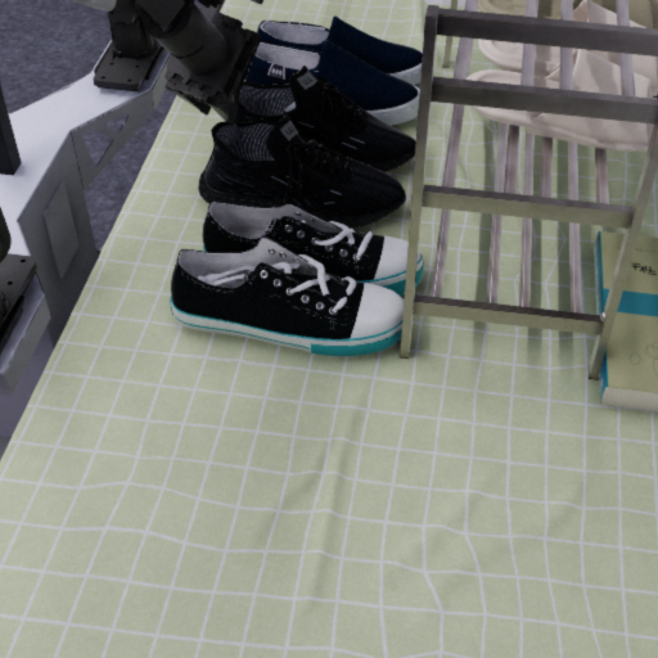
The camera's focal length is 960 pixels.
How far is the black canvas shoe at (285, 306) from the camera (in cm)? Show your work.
Actual span ≈ 10.2 cm
Opposite edges: (278, 344), (296, 254)
Span in pixels = √((296 - 278)² + (344 - 254)²) = 92 px
Depth = focal length · actual span / span in pixels = 960 · 10.2 / 92 = 106.4 cm
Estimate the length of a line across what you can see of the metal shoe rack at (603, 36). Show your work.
Actual span ≈ 22.2 cm
Opposite edges: (414, 168), (650, 194)
Span in pixels = √((650 - 414)² + (194 - 168)²) = 237 px
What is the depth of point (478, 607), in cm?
87.8
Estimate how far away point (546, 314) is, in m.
1.031
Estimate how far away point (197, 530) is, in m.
0.923
